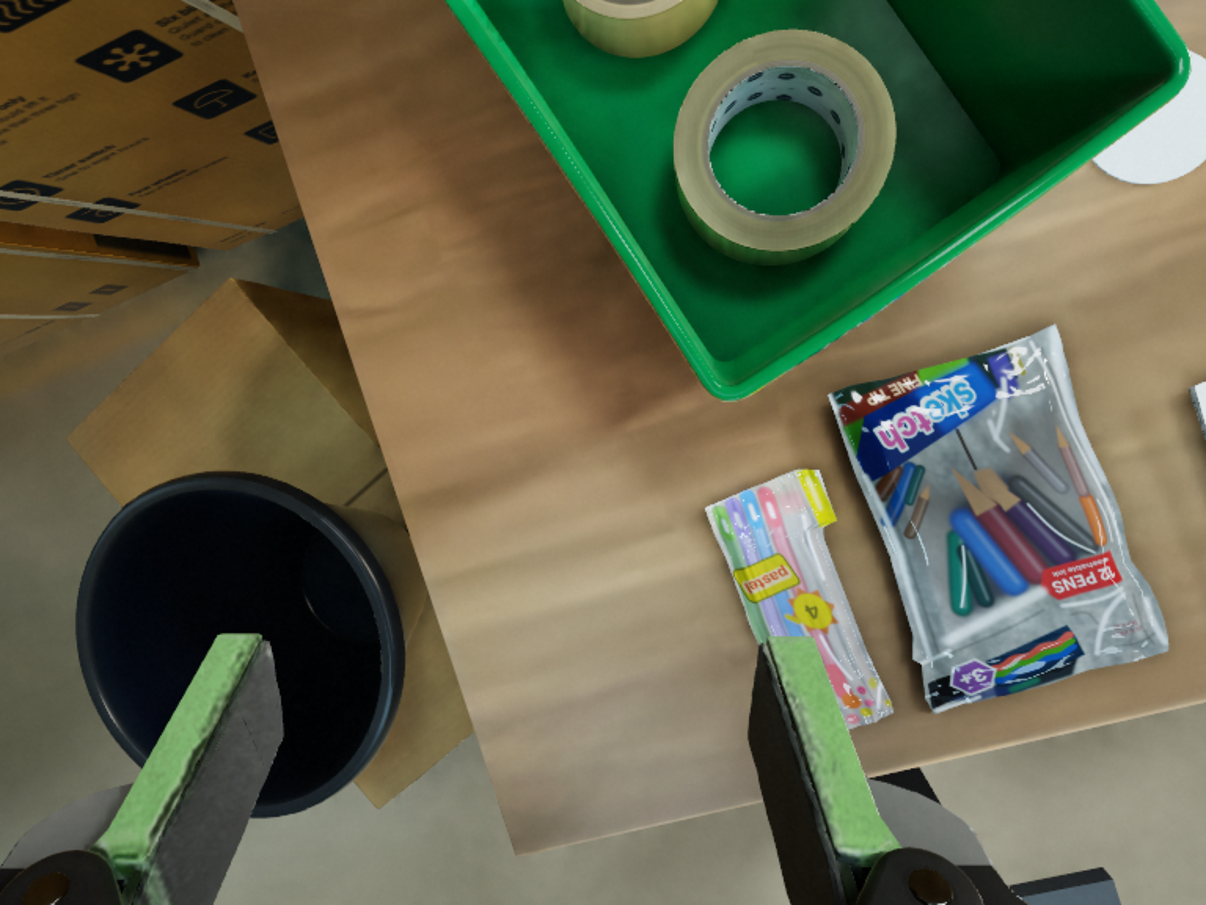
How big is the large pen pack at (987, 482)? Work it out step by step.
Actual size ≈ 19.0 cm
Edge pixels: (949, 363), (1052, 683)
Apparent size = √((1052 − 949)² + (683 − 363)²) = 336 px
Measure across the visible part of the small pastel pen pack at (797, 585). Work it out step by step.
Actual size ≈ 15.6 cm
Edge pixels: (760, 484), (851, 728)
Apparent size = √((851 − 760)² + (728 − 484)²) = 260 px
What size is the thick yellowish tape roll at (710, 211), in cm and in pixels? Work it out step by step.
Actual size ≈ 11.3 cm
Edge pixels: (704, 69), (856, 221)
Apparent size = √((856 − 704)² + (221 − 69)²) = 215 px
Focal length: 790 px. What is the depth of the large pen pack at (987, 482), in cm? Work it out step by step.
Depth = focal length × actual size / apparent size = 790 × 19.0 / 336 = 44.7 cm
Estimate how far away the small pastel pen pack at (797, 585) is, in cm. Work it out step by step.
Depth = focal length × actual size / apparent size = 790 × 15.6 / 260 = 47.4 cm
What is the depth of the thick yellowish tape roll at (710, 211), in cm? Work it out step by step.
Depth = focal length × actual size / apparent size = 790 × 11.3 / 215 = 41.5 cm
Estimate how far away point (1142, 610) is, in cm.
43.2
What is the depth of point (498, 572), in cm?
50.9
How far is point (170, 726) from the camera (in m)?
0.109
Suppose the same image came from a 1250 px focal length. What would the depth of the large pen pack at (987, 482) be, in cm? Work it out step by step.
Depth = focal length × actual size / apparent size = 1250 × 19.0 / 336 = 70.7 cm
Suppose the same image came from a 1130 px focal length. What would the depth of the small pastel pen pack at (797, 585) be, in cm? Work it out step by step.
Depth = focal length × actual size / apparent size = 1130 × 15.6 / 260 = 67.8 cm
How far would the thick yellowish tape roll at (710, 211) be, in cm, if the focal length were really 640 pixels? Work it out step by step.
Depth = focal length × actual size / apparent size = 640 × 11.3 / 215 = 33.6 cm
